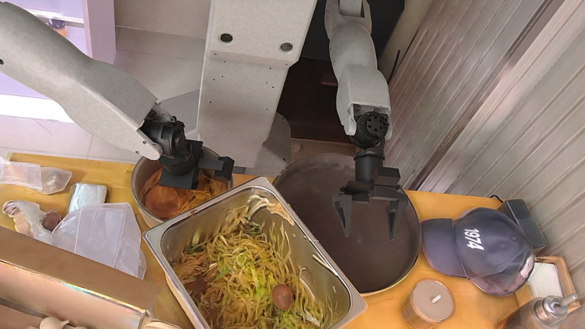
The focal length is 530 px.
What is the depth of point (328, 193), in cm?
122.8
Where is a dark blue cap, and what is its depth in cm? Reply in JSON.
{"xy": [508, 264], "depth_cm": 113.1}
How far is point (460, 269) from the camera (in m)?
1.173
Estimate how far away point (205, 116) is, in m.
1.295
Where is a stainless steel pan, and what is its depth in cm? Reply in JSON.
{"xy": [193, 227], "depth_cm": 98.6}
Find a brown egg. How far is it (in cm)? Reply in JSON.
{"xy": [279, 291], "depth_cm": 99.6}
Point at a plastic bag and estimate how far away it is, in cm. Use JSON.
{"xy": [52, 179], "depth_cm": 105.4}
